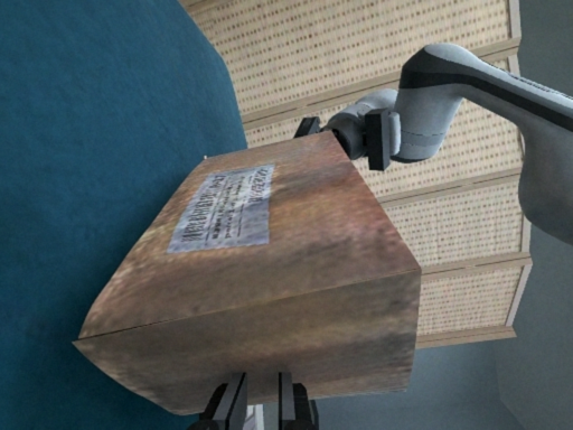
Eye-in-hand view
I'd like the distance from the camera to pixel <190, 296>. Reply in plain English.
It's roughly 0.112 metres from the lens.
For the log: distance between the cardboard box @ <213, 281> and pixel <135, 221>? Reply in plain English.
Close to 0.141 metres.
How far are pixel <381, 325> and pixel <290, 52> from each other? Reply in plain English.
Somewhere around 1.149 metres.
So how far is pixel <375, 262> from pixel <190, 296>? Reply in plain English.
Straight line: 0.086 metres.
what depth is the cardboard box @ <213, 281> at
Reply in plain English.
Its depth is about 0.116 metres.
